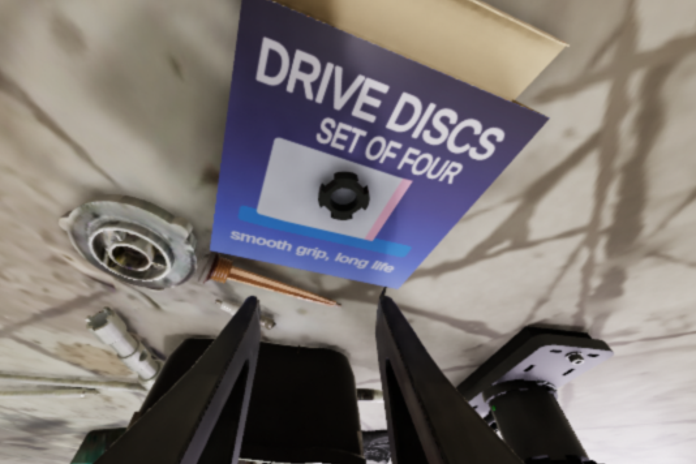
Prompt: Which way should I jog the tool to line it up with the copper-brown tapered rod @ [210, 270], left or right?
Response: left

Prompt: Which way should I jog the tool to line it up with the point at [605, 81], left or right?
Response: right

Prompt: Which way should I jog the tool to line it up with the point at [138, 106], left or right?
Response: left

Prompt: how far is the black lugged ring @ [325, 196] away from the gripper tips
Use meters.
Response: around 0.052 m

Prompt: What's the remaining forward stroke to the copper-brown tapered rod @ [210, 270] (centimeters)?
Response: around 6.3 cm

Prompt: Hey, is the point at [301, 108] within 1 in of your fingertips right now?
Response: no

